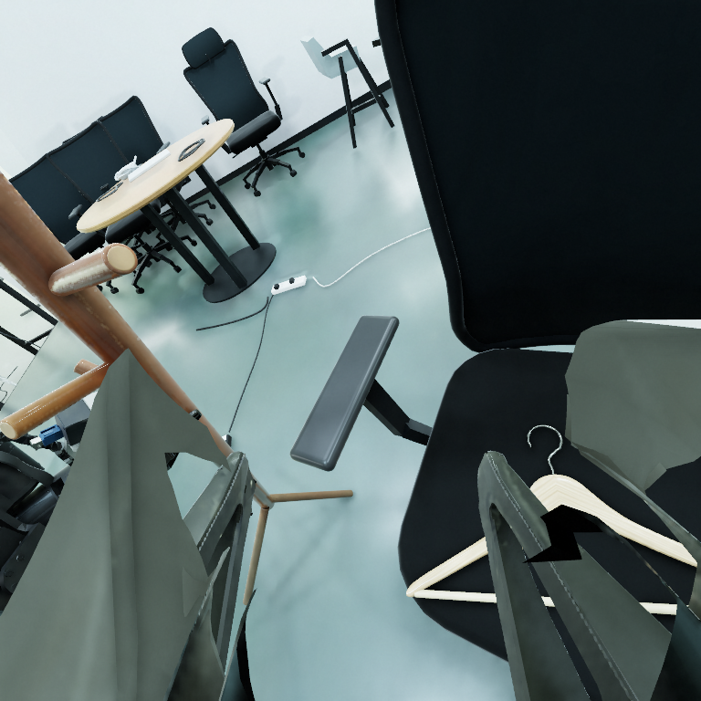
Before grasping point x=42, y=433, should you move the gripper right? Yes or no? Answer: No.
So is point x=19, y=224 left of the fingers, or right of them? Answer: Left.
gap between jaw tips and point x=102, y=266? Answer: 0.177 meters.
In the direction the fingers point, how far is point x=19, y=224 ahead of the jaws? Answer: 0.147 meters.
